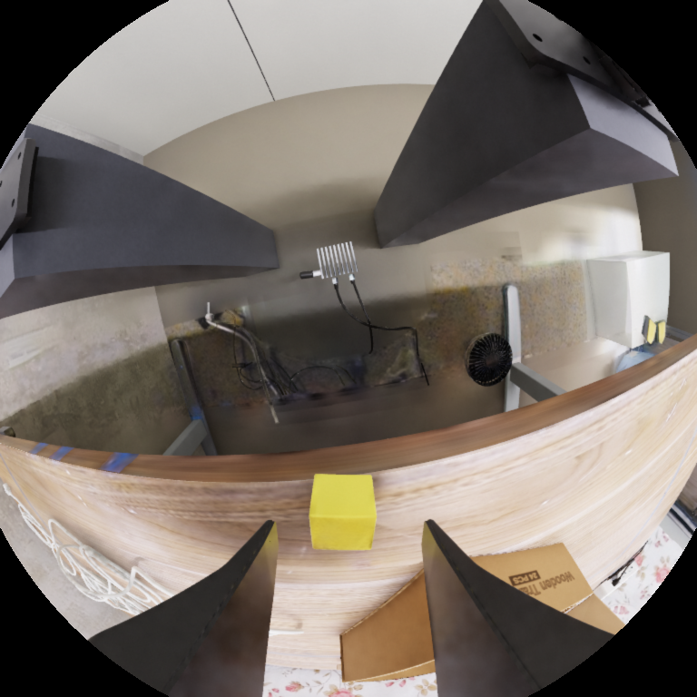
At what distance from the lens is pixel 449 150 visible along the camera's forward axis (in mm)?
223

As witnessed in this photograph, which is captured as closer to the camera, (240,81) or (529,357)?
(240,81)

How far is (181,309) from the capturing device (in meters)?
0.941

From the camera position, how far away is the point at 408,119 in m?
0.748

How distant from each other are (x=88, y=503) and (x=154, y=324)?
0.984 m

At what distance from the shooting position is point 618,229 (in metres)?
0.828

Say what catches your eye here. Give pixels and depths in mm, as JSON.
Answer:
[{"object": "yellow block", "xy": [348, 513], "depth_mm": 83}, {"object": "white ethernet cable", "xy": [160, 586], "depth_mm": 114}, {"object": "white box", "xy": [623, 299], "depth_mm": 721}]

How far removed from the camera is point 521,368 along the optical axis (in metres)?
0.925

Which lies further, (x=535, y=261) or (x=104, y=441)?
(x=535, y=261)

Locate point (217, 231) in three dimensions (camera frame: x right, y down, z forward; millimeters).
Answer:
(-249, -221, 438)

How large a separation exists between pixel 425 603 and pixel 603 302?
1440 millimetres

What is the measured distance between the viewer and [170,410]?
91.7cm

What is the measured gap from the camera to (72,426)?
0.437 metres

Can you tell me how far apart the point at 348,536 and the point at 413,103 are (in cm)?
123.5

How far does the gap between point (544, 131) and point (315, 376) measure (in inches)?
38.94

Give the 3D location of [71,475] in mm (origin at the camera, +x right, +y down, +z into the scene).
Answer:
(-223, 102, 116)

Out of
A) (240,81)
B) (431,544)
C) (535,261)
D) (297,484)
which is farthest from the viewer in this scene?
(535,261)

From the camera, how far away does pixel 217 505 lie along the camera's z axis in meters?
0.112
